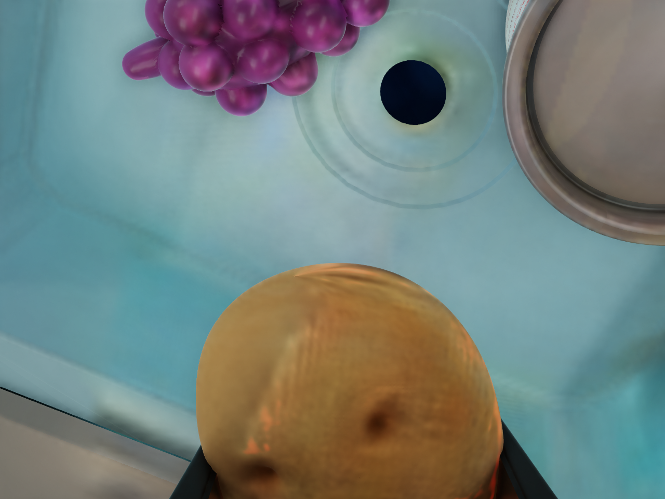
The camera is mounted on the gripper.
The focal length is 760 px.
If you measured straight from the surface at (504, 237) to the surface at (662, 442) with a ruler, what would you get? approximately 0.070m
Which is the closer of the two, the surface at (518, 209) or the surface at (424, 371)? the surface at (424, 371)
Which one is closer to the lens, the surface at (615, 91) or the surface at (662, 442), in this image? the surface at (615, 91)
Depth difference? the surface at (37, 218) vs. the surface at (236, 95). approximately 0.049m
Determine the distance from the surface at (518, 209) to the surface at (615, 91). approximately 0.069m
